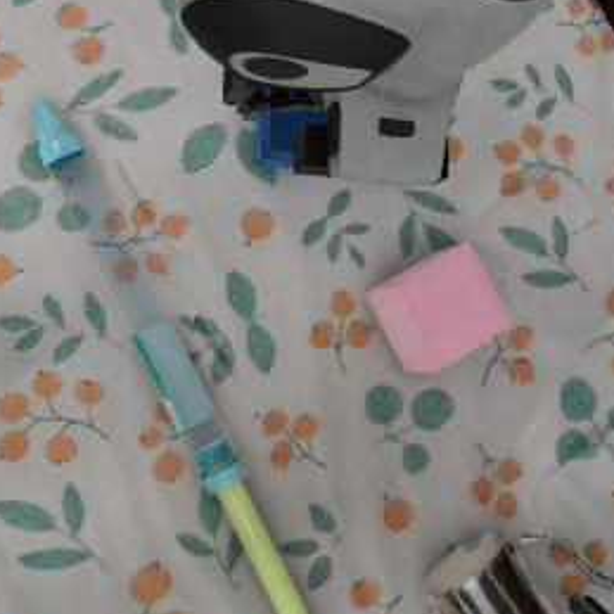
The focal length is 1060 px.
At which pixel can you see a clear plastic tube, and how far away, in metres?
(167, 380), 0.765 metres

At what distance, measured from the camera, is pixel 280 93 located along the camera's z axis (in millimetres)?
710

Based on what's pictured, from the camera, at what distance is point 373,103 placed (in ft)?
1.929

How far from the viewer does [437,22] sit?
0.482 metres

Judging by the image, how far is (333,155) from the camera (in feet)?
1.968

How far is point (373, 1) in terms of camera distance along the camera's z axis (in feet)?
1.547

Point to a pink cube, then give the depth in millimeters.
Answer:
(427,323), 775 millimeters
